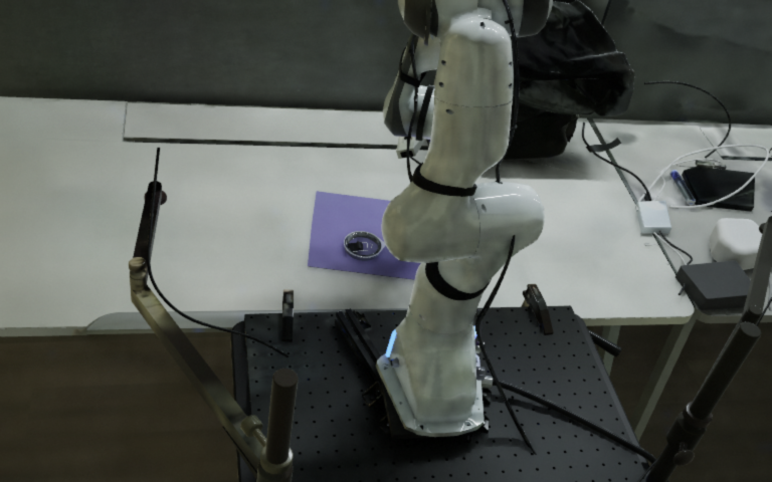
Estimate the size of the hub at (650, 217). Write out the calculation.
True span ~ 8.0 cm
Endpoints: (637, 217), (669, 217)
Apparent span = 669 - 637 = 32 px
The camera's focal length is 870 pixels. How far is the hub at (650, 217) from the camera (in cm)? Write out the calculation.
Distance = focal length * true span / apparent span = 870 * 8.0 / 32 = 217.5 cm
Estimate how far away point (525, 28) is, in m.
1.23
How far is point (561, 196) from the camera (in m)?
2.19
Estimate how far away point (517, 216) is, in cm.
128.2
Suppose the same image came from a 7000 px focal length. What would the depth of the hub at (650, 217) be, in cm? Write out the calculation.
Distance = focal length * true span / apparent span = 7000 * 8.0 / 32 = 1750.0 cm
